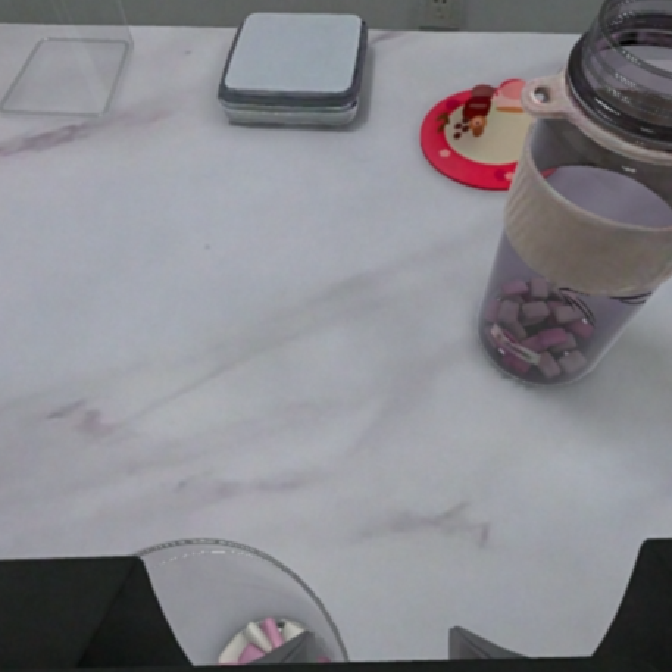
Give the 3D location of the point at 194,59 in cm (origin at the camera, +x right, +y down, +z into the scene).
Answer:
(-12.9, -25.3, 50.7)

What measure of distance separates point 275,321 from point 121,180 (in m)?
0.184

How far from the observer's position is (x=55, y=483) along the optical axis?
32.1 cm

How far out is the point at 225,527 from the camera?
0.305 metres

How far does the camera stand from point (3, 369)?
359mm

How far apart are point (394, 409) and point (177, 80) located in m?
0.361

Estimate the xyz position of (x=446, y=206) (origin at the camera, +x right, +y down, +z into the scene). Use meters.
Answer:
(0.081, -0.095, 0.407)

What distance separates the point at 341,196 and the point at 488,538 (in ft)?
0.838

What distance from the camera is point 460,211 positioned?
405 millimetres

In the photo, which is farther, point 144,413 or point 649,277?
point 144,413

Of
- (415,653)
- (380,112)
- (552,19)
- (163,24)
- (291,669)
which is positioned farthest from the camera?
(163,24)

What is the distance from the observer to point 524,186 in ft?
0.752

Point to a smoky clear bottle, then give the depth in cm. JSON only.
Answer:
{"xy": [628, 193], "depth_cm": 19.1}

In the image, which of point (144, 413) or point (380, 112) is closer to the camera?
point (144, 413)

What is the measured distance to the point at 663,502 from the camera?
0.982 ft

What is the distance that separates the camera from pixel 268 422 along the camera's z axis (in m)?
0.333

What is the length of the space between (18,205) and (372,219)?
0.271m

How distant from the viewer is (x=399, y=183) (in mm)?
421
